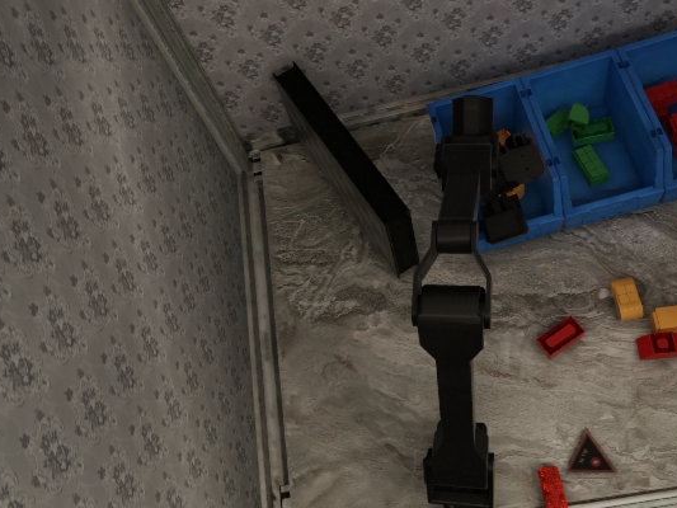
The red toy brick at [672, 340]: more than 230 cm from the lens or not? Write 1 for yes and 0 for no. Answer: 0
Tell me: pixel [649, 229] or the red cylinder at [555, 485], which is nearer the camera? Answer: the red cylinder at [555, 485]
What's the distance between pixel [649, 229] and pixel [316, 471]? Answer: about 63 cm
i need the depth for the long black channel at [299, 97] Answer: about 125 cm
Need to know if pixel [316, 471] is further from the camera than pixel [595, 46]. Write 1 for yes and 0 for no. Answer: 0
